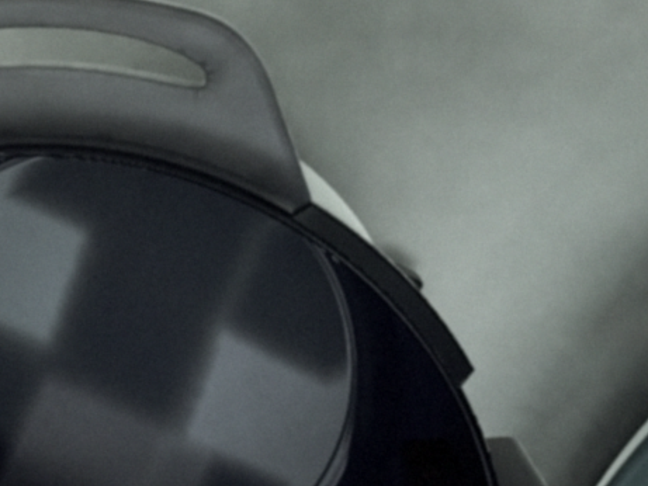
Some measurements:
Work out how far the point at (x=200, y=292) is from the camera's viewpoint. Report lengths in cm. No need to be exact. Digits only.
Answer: 22
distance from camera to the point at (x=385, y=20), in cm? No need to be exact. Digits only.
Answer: 22
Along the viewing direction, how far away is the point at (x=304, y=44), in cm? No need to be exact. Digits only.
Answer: 22
